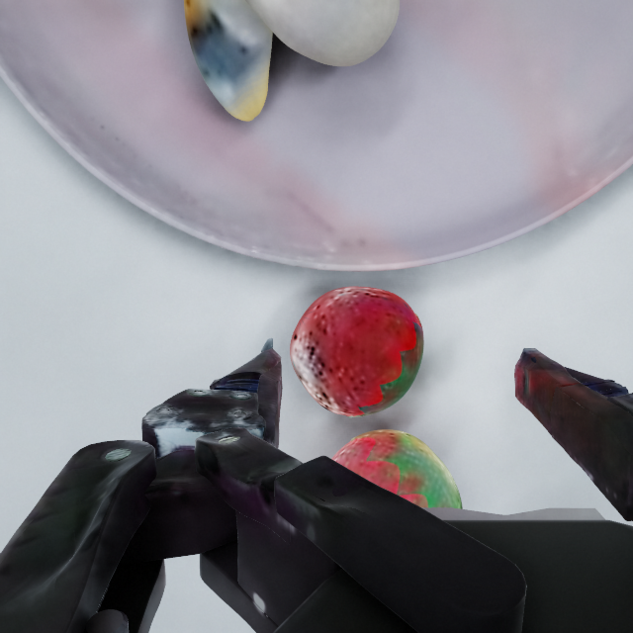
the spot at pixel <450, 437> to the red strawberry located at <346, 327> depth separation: 2 inches.
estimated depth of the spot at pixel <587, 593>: 3 inches.
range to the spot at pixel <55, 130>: 7 inches.
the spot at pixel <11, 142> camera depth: 8 inches.
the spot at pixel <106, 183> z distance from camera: 7 inches.
